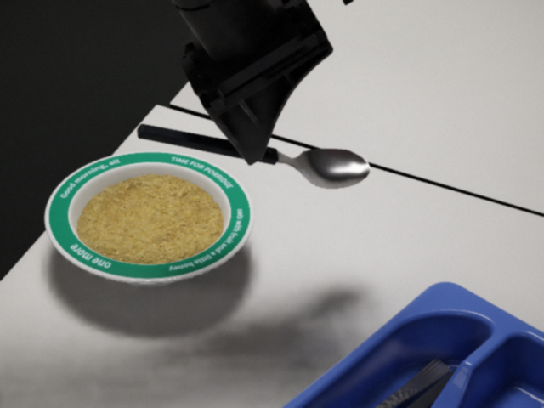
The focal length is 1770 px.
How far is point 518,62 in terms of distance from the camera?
1.686m

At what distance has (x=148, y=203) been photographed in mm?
1445

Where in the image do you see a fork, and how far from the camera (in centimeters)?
[427, 379], 133.8 centimeters

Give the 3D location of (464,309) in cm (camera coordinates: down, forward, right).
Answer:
(8.0, 133.7, 14.5)

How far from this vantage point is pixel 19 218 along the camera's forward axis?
8.659 feet

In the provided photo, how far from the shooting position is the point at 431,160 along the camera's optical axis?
156.1 centimetres

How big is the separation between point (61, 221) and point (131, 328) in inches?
4.10

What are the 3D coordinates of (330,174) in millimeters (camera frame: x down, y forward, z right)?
(-23, 1369, 45)

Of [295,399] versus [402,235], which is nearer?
[295,399]

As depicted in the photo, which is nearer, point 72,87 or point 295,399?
point 295,399

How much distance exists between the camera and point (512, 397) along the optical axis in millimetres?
1331

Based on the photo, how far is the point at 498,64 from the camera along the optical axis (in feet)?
5.519

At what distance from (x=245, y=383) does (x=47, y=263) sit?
211 millimetres

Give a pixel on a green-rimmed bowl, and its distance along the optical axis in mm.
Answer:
[80,187], 1441 mm

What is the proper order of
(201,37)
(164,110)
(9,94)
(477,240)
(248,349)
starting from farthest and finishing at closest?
(9,94) > (164,110) > (477,240) > (248,349) > (201,37)

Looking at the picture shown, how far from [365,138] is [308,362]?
29.5cm

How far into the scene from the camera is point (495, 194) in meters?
1.526

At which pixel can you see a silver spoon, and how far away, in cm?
(329,167), 137.3 cm

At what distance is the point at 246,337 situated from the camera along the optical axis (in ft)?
4.515

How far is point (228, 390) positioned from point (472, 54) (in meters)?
0.511
